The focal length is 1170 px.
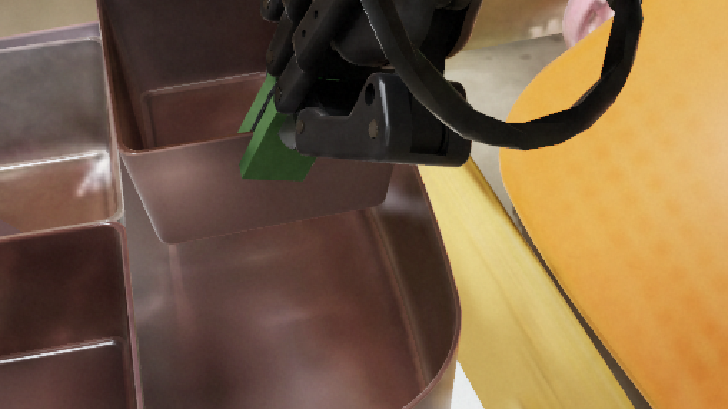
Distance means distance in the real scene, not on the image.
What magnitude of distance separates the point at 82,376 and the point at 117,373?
0.042ft

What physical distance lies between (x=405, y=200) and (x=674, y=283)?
5.77 inches

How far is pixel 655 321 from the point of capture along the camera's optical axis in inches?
19.77

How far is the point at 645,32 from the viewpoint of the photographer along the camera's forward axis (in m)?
0.56

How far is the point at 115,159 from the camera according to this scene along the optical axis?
0.41 m

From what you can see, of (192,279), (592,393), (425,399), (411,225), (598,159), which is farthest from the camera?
(598,159)

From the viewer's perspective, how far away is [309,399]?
415 millimetres

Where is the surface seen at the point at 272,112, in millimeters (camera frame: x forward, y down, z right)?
(372, -29, -29)

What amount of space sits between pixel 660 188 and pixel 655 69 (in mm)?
59

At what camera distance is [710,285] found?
19.56 inches

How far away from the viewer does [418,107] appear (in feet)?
1.00

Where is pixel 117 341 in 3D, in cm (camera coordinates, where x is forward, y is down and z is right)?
(42.9, 5.0, -9.1)

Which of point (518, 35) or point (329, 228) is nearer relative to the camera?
point (329, 228)

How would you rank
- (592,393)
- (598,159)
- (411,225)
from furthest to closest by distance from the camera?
(598,159), (592,393), (411,225)

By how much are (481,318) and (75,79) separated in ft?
0.69

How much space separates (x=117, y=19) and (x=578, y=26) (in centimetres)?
25.9

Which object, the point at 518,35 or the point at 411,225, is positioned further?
the point at 518,35

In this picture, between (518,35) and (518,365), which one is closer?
(518,365)

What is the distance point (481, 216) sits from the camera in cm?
57.6

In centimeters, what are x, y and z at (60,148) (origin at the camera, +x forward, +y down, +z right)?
(49.0, -2.4, -12.8)

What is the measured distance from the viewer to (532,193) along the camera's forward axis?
55.1cm

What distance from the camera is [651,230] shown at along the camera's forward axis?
0.52 m

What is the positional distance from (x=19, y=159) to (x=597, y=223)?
0.836ft
